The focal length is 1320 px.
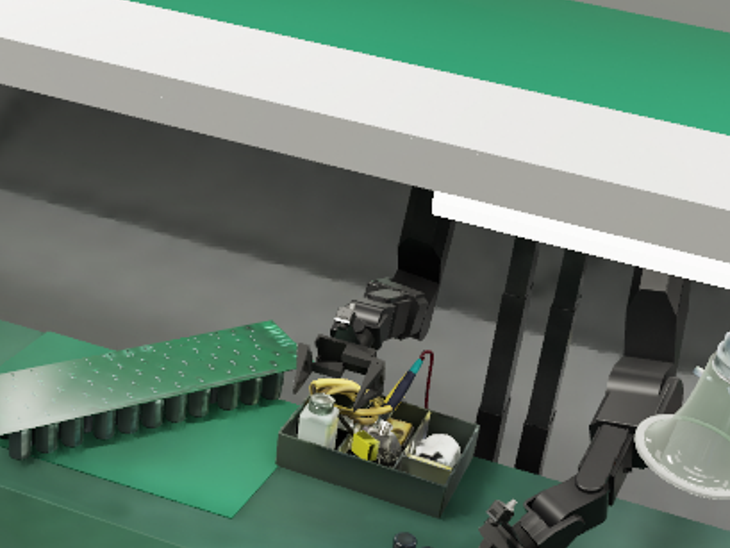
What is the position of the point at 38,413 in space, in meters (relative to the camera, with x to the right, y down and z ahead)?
(-0.525, 0.224, 2.117)

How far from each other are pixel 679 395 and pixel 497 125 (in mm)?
1450

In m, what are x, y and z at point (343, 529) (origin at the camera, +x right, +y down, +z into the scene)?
(-0.034, 0.400, 2.064)

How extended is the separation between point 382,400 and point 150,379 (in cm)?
39.8

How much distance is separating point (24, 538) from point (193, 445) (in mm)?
352

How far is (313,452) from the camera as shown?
214.9 cm

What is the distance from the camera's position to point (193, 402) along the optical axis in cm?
226.6

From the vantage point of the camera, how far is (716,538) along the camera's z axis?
85.20 inches

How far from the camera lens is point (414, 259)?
2.439m

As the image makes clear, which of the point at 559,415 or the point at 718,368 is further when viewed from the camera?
the point at 559,415

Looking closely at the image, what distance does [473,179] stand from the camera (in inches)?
29.26

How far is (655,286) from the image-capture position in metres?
2.147

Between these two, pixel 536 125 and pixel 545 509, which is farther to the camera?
pixel 545 509

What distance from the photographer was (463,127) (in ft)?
2.509

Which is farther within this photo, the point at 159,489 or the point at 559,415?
the point at 559,415

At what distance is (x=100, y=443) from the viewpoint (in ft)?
7.147

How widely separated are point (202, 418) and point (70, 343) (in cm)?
33.4
